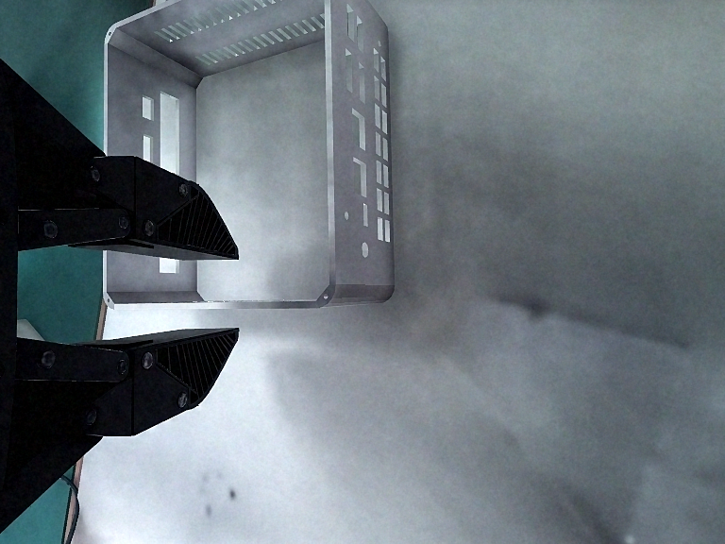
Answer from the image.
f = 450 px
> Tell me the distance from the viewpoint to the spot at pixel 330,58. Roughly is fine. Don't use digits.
Sixteen centimetres.
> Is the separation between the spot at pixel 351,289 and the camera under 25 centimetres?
Yes.
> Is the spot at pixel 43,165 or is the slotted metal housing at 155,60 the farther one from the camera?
The slotted metal housing at 155,60.
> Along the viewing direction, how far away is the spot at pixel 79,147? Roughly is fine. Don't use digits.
Eleven centimetres.
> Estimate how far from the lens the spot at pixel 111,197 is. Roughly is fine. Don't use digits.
Twelve centimetres.
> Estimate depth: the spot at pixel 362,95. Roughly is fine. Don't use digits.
Nineteen centimetres.
